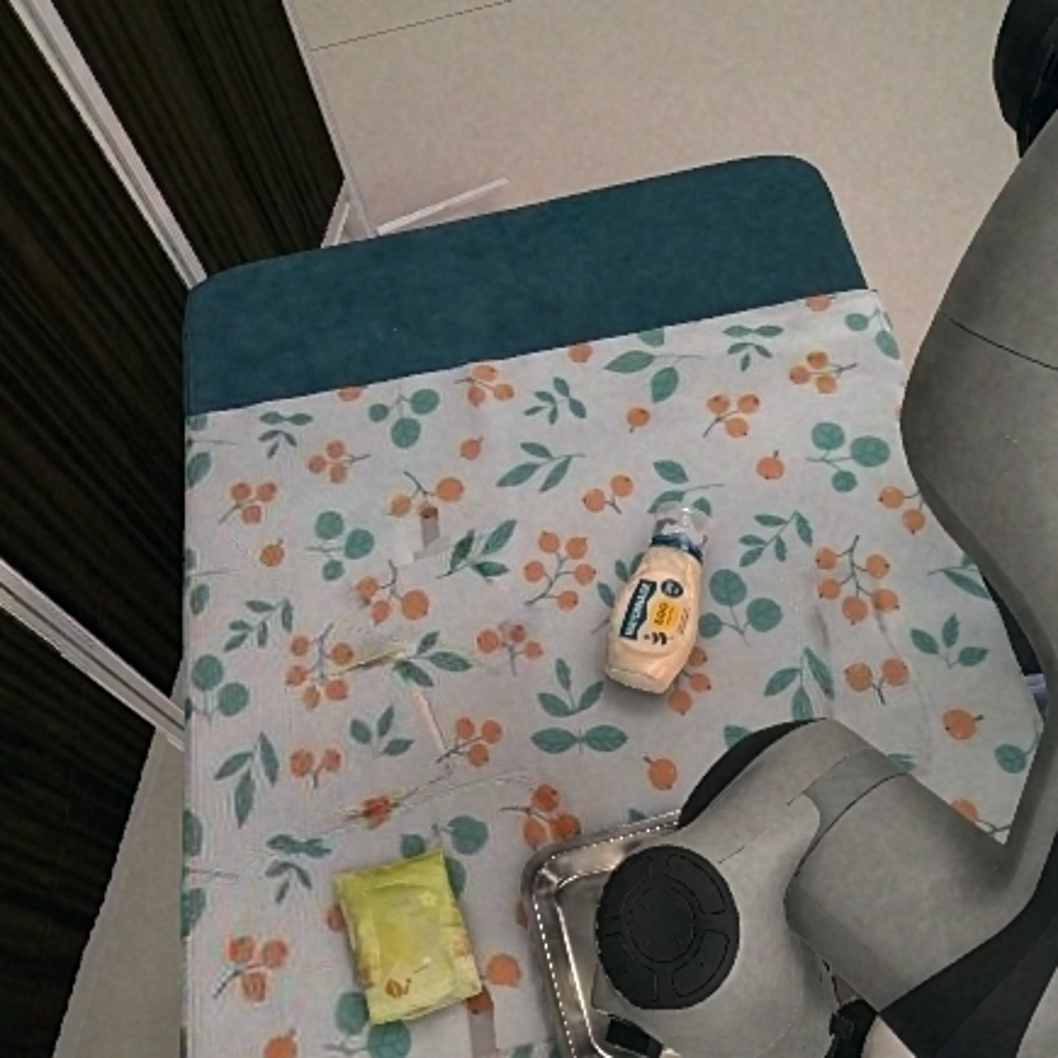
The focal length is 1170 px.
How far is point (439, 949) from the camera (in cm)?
91.0
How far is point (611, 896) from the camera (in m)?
0.537
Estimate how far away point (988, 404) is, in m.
0.454
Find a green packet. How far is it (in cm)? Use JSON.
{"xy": [402, 947], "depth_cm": 91.3}
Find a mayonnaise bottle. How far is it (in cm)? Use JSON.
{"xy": [660, 638], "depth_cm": 96.7}
